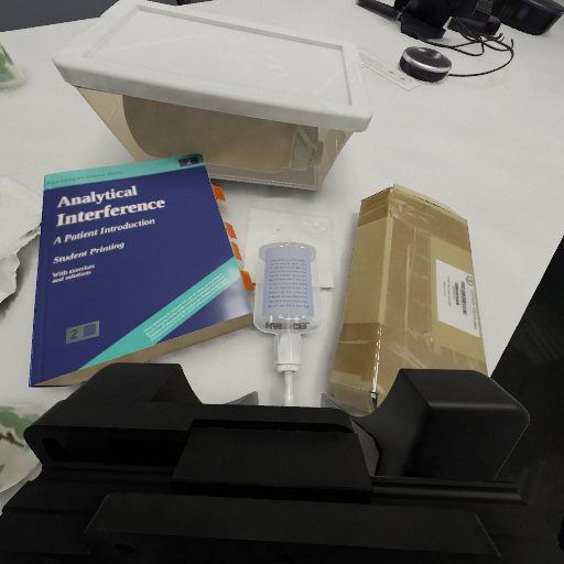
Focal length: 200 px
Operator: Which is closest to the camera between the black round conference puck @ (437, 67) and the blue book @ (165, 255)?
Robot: the blue book
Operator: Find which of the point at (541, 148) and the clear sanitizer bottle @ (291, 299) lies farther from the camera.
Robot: the point at (541, 148)
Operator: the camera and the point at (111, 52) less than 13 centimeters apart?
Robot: nope
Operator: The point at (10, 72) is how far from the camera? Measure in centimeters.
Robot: 35.7 centimeters
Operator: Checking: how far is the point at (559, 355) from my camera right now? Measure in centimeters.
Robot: 105.3 centimeters
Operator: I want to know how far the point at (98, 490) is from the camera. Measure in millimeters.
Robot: 33 millimeters
